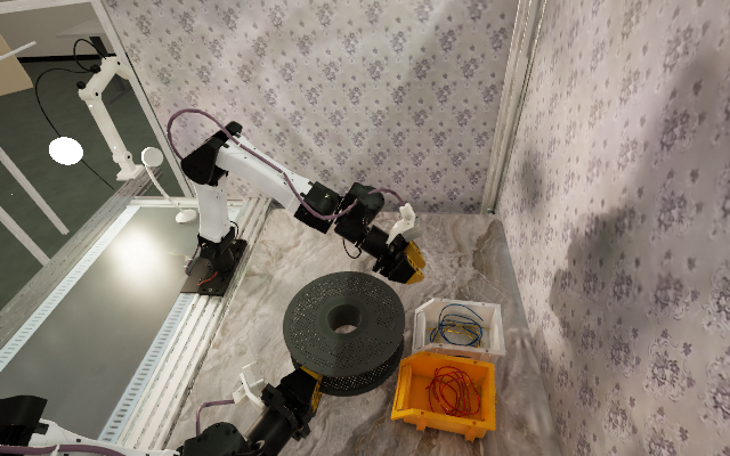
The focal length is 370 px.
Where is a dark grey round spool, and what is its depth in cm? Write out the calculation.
Location: (371, 312)
Edges: (343, 271), (343, 396)
Size in the image = 396 - 271 = 125 px
Actual size ≈ 20.7 cm
Depth = focal length * actual size / size in the image = 370 * 20.7 / 125 = 61.3 cm
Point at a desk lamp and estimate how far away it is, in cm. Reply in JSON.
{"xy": [156, 160], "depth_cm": 107.7}
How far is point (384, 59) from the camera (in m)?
0.925
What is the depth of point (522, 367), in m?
0.783
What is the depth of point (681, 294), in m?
0.384
